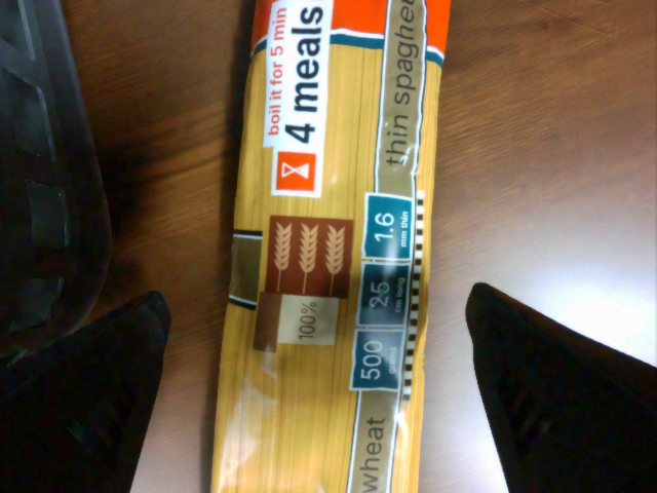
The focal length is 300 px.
Distance the end effector must still advance to draw level with the spot at pixel (x=473, y=156) in millimetres? Format: JSON
=> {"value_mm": 67}
Align with the spot at pixel (x=120, y=73): left or right? Format: JSON
=> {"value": "left"}
my fingertips and the spot at pixel (x=183, y=125), less than 90 mm apart? Format: JSON
=> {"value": false}
Along the approach direction, how far is the spot at pixel (x=120, y=73) past the fingertips in millimetres? Format: JSON
=> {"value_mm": 102}
How far is the spot at pixel (x=473, y=156) laterally from where the fingertips are in millimetres? Format: JSON Use signs: + is right.
=> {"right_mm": 75}
